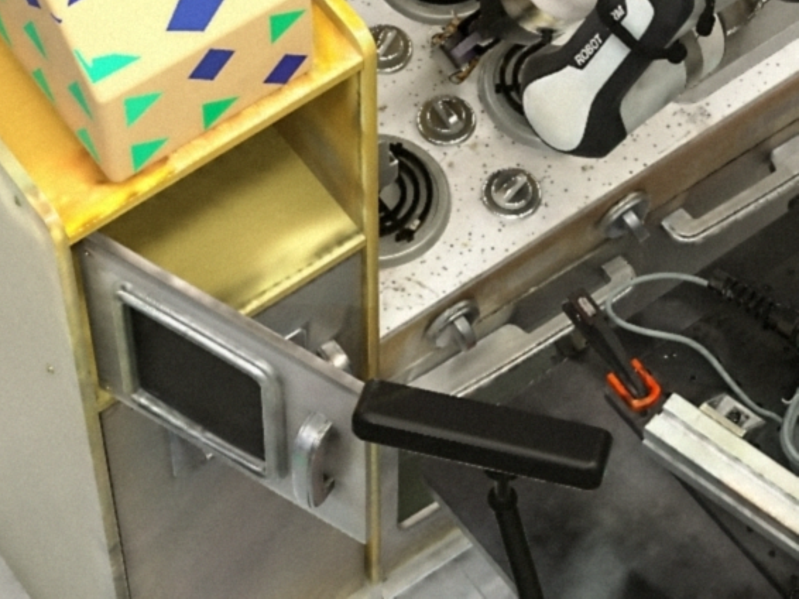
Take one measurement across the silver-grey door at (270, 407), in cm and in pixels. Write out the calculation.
Physical size ≈ 25.1 cm
Edges: (84, 299), (371, 467)
Apparent size = √((371 - 84)² + (467 - 299)²) = 333 px
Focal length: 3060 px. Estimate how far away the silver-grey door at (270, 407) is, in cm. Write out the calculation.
Distance from the camera = focal length · physical size / apparent size = 3060 · 25.1 / 333 = 230.6 cm
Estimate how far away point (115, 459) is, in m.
2.495
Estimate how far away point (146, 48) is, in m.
2.112
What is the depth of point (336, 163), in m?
2.436
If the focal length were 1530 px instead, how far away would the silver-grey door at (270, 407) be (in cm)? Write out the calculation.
Distance from the camera = focal length · physical size / apparent size = 1530 · 25.1 / 333 = 115.3 cm
